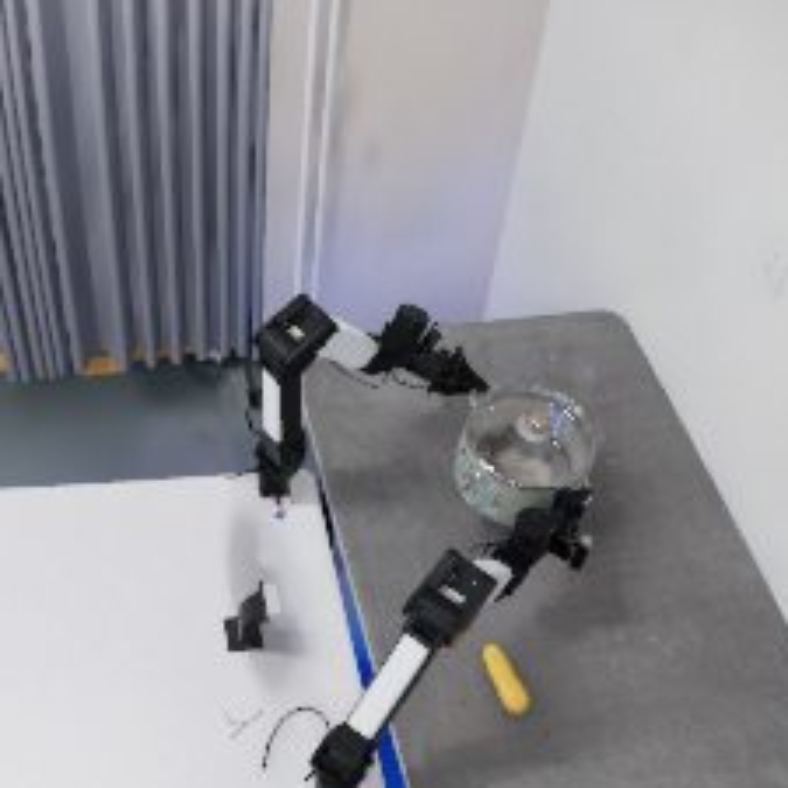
Operator: For the clear glass lid seen at [523, 432], is its width over 0.4 ft?
Robot: Yes.
Operator: How far is the clear glass lid seen at [523, 432] from me, looking through this camera? No need to be exact. Answer in a sentence.
Robot: From the viewpoint of this photo, the clear glass lid seen at [523, 432] is 6 ft away.
